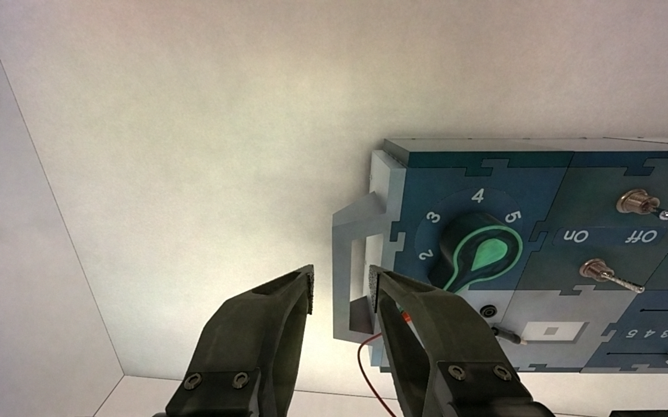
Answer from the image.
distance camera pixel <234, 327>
6.5 cm.

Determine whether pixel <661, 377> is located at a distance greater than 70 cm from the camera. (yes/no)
No.

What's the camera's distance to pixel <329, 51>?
17.8 cm.

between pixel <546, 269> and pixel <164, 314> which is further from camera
Pixel <164, 314>.

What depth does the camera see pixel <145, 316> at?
30.2 cm.

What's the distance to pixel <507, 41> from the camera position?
17.4 cm.

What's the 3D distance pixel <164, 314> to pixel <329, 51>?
37.9 cm.

